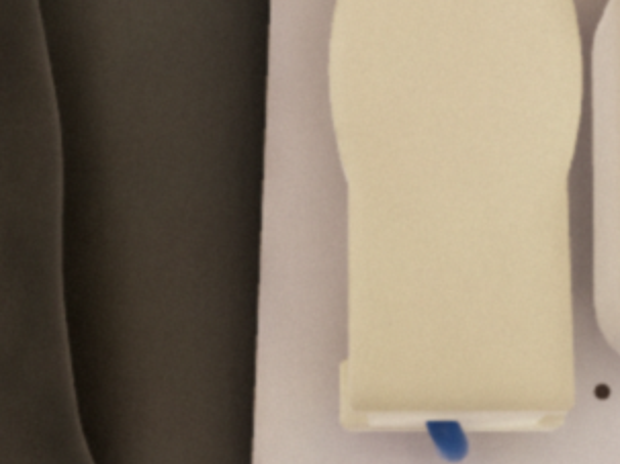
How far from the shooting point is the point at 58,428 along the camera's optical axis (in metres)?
0.17

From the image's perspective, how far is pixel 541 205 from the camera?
0.14m

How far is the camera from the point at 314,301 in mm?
173

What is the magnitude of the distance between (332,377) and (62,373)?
31 mm

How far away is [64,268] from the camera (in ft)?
0.63

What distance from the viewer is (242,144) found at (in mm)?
195

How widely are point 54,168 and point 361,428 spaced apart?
0.158 ft

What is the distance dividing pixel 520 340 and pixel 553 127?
0.02 m

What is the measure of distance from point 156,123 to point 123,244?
0.66 inches

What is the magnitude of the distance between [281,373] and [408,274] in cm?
4.0

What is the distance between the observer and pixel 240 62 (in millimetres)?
197

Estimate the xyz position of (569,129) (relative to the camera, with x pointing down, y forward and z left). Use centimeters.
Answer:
(-1.0, 13.8, -2.4)

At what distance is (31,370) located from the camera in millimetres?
165

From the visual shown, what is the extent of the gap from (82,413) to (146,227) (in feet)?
0.08

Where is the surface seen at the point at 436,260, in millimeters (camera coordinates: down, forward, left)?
(3, 136, -12)

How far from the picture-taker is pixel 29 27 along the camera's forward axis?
17.8 centimetres

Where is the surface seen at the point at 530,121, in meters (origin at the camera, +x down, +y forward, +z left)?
(-0.010, 0.138, -0.021)

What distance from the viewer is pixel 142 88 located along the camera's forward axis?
0.647 feet
